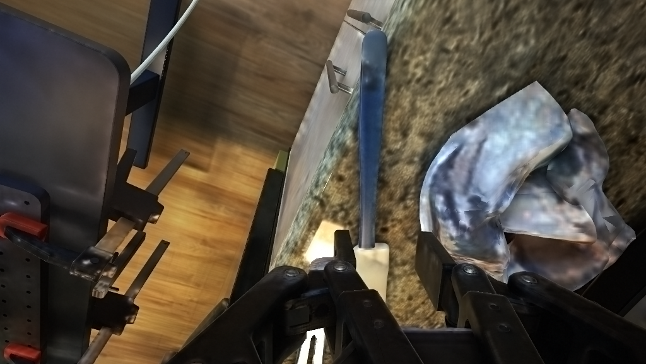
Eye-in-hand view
- measured distance the surface at (173, 2) to the silicone scraper at (369, 139) (millimeters): 892
- greater camera distance (the surface at (151, 124), the silicone scraper at (369, 139)): surface at (151, 124)
- the surface at (173, 2)/the surface at (293, 122) farther from lens: surface at (293, 122)
- closer: the surface at (407, 214) or the surface at (191, 143): surface at (407, 214)
- the surface at (240, 138) depth (from camera) (millimeters): 1156
